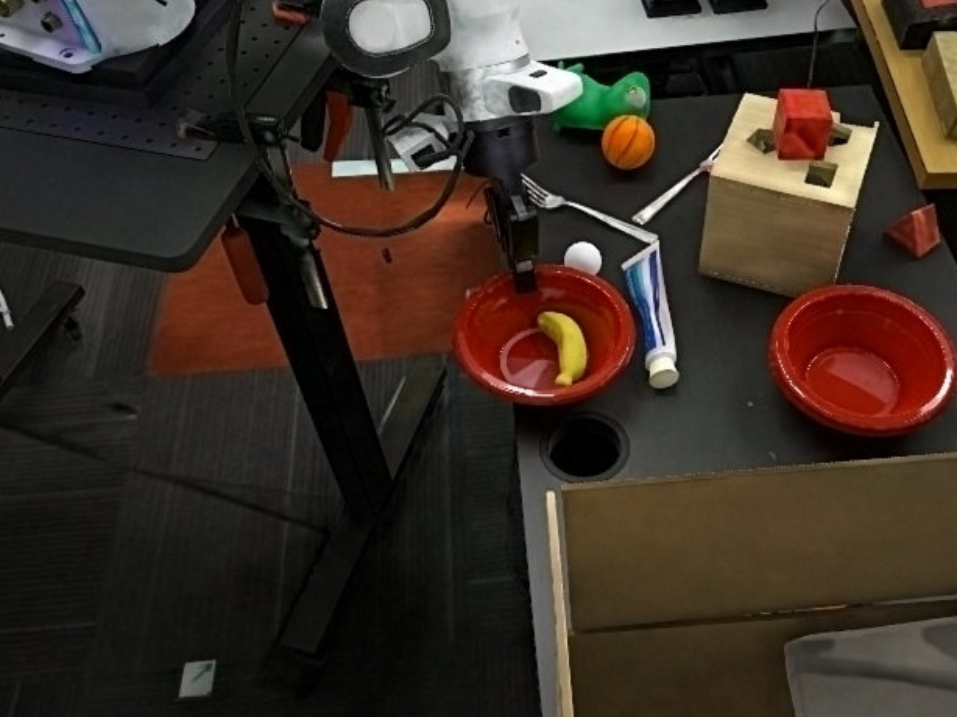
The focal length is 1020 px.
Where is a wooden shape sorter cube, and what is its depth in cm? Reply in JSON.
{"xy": [801, 231], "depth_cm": 102.1}
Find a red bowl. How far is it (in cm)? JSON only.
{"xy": [521, 370], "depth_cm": 102.4}
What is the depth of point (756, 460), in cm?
96.5
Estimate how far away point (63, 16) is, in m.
0.95
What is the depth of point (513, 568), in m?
1.70
